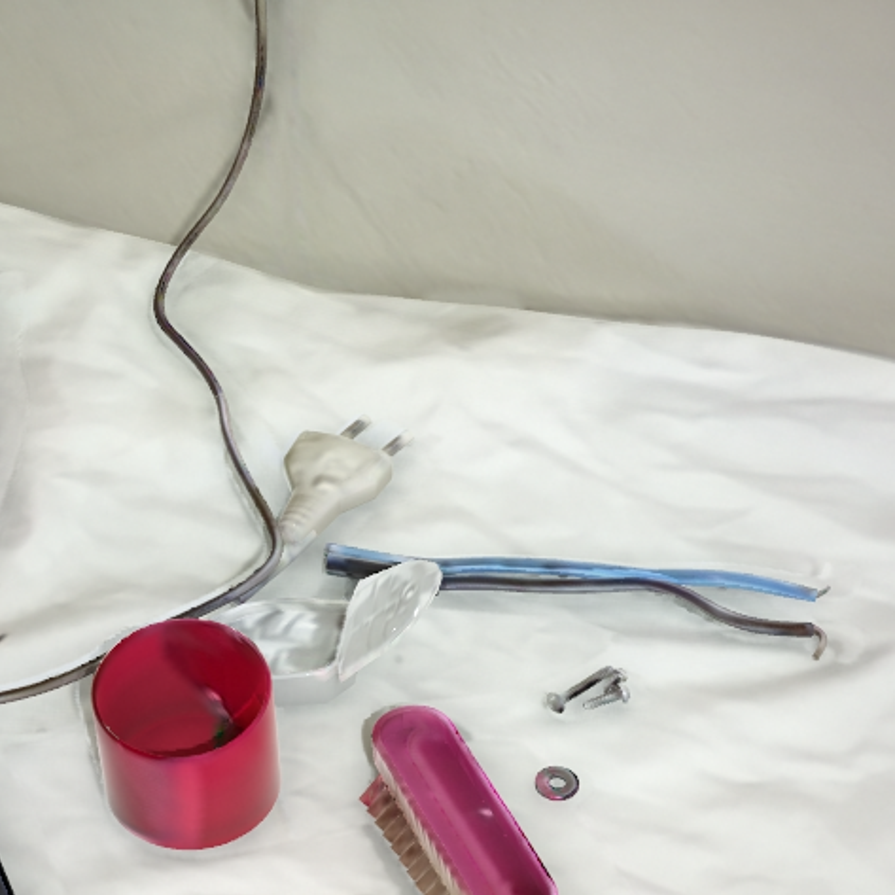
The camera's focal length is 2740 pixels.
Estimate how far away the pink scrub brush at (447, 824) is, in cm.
86.6
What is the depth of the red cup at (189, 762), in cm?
82.7
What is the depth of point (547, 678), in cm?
87.8
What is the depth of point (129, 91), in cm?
104.8
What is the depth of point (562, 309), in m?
1.021
